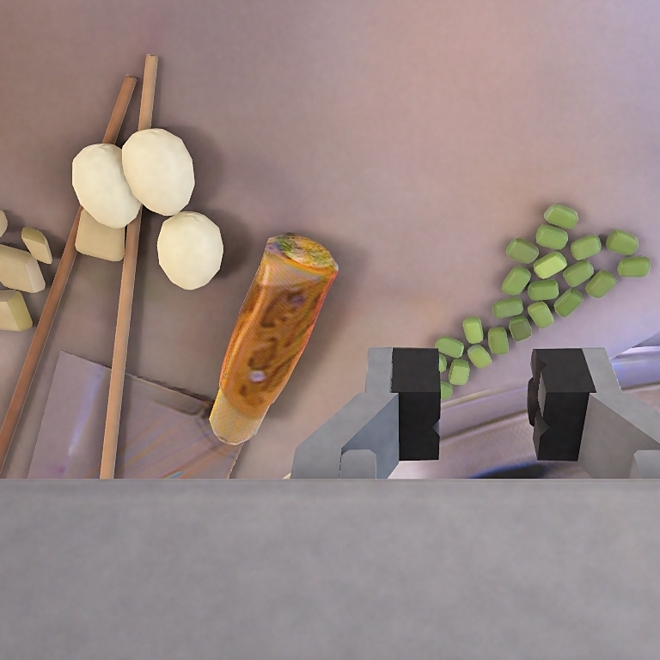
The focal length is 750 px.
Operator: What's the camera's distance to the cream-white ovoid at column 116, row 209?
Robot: 27.0 centimeters.
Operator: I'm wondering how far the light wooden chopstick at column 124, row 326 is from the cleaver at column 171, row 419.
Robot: 5.6 centimeters.
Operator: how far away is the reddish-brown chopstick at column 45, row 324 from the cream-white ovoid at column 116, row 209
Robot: 7.6 centimeters.
